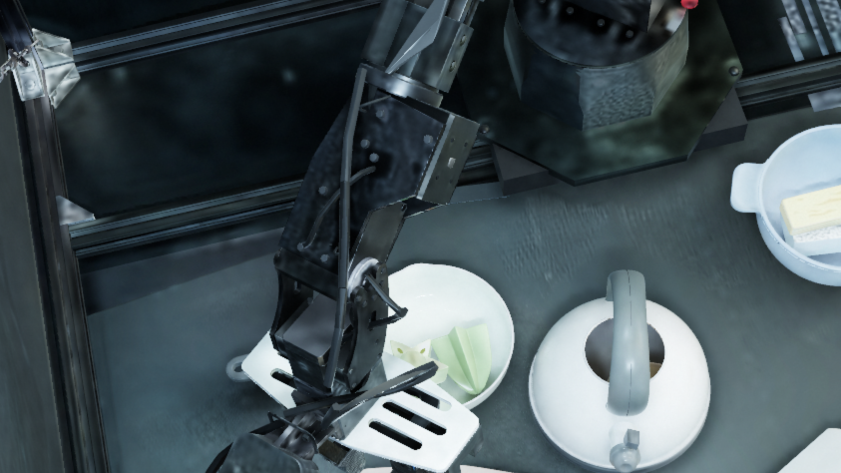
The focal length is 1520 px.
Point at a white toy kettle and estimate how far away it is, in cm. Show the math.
Location: (620, 336)
Edges: (552, 447), (688, 326)
Size in pixels = √((688 - 552)² + (447 - 326)²) = 182 px
Physical size ≈ 12.4 cm
Depth = focal length × physical size / size in pixels = 1520 × 12.4 / 182 = 103.6 cm
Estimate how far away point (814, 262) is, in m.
1.04
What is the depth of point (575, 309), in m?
1.06
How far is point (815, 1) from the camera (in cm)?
119.7
